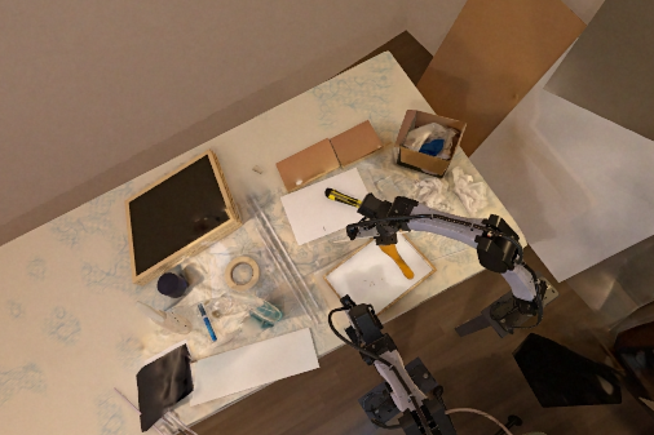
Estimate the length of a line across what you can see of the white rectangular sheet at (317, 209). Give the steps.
True span ≈ 29.1 cm
Edge pixels: (289, 221), (366, 190)
Span in pixels = sqrt((366 - 289)^2 + (221 - 190)^2) = 83 px
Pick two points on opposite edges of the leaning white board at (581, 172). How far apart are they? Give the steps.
True span ≈ 71.7 cm
Edge pixels: (512, 109), (650, 236)
Span in pixels = sqrt((650 - 512)^2 + (236 - 109)^2) = 188 px
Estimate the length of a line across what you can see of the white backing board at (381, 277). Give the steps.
True span ≈ 19.2 cm
Edge pixels: (360, 250), (397, 296)
Span in pixels = sqrt((397 - 360)^2 + (296 - 250)^2) = 59 px
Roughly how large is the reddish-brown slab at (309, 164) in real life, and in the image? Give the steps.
True span ≈ 21.3 cm
Edge pixels: (281, 179), (334, 152)
Span in pixels = sqrt((334 - 281)^2 + (179 - 152)^2) = 59 px
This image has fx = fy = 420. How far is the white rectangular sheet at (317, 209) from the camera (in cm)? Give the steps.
Depth = focal length * true span / span in pixels = 420 * 29.1 / 83 = 147.3 cm
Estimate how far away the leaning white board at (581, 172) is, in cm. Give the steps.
Depth = focal length * true span / span in pixels = 420 * 71.7 / 188 = 160.2 cm
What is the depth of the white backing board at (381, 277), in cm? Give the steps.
Depth = focal length * true span / span in pixels = 420 * 19.2 / 59 = 136.7 cm
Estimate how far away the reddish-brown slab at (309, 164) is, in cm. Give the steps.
Depth = focal length * true span / span in pixels = 420 * 21.3 / 59 = 151.6 cm
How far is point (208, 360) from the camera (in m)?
1.335
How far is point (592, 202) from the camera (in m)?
1.645
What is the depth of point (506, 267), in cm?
96.0
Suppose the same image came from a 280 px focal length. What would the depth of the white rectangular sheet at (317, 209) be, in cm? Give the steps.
Depth = focal length * true span / span in pixels = 280 * 29.1 / 83 = 98.2 cm
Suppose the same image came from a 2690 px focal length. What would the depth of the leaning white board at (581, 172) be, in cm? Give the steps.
Depth = focal length * true span / span in pixels = 2690 * 71.7 / 188 = 1025.9 cm
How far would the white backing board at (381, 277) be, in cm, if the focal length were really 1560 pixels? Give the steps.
Depth = focal length * true span / span in pixels = 1560 * 19.2 / 59 = 507.7 cm
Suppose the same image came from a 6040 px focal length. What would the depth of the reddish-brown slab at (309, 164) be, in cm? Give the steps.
Depth = focal length * true span / span in pixels = 6040 * 21.3 / 59 = 2180.5 cm
